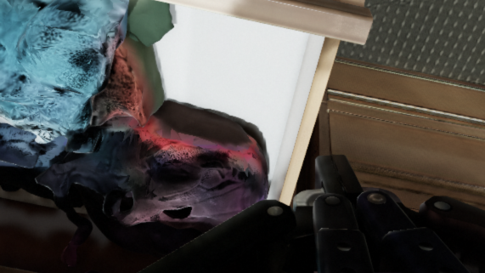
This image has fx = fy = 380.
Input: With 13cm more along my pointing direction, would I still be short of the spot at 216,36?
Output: yep
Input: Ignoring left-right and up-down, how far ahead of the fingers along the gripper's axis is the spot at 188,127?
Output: The spot at 188,127 is 290mm ahead.
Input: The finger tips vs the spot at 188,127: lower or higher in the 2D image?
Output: In the 2D image, the finger tips appear lower than the spot at 188,127.
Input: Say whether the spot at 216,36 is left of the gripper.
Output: yep
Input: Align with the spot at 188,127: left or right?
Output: Should be left.
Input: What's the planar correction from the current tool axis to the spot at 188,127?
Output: Shift 120mm to the left and 81mm down.
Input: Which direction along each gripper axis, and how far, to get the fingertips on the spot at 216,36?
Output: It's 85mm to the left, 24mm up and 313mm forward in the gripper's frame.
